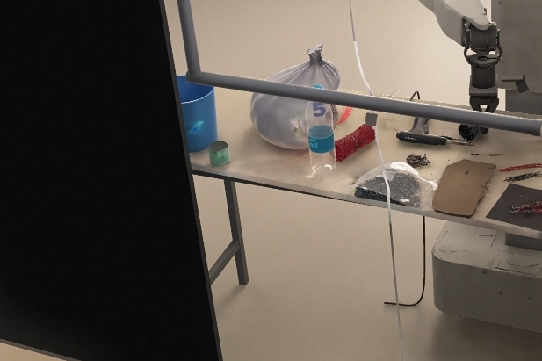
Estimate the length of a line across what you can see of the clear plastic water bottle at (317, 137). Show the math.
True span ≈ 6.1 cm
Edge pixels: (308, 138), (333, 136)
Apparent span = √((333 − 308)² + (138 − 136)²) = 25 px
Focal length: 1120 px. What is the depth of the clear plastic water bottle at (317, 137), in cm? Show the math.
Depth = focal length × true span ÷ apparent span = 1120 × 6.1 ÷ 25 = 273.3 cm
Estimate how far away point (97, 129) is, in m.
2.843
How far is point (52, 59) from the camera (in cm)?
279.1
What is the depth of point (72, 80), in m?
2.796
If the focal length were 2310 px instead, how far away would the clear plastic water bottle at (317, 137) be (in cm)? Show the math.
Depth = focal length × true span ÷ apparent span = 2310 × 6.1 ÷ 25 = 563.6 cm
